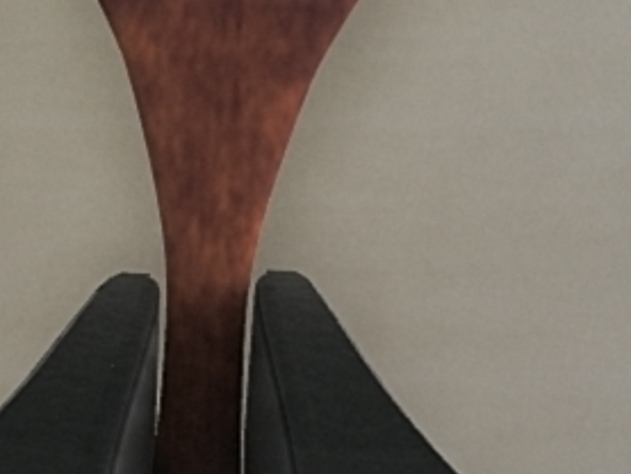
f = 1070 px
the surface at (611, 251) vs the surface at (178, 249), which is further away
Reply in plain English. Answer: From the camera's viewpoint, the farther of the surface at (611, 251) and the surface at (178, 249) is the surface at (611, 251).
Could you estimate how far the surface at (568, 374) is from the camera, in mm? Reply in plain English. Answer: From the viewpoint of this photo, the surface at (568, 374) is 152 mm away.
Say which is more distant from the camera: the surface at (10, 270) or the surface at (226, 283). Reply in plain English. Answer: Between the surface at (10, 270) and the surface at (226, 283), the object deeper in the scene is the surface at (10, 270).
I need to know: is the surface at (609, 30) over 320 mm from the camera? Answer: No
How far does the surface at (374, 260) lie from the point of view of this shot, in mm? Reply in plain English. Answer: From the lens, the surface at (374, 260) is about 145 mm away.
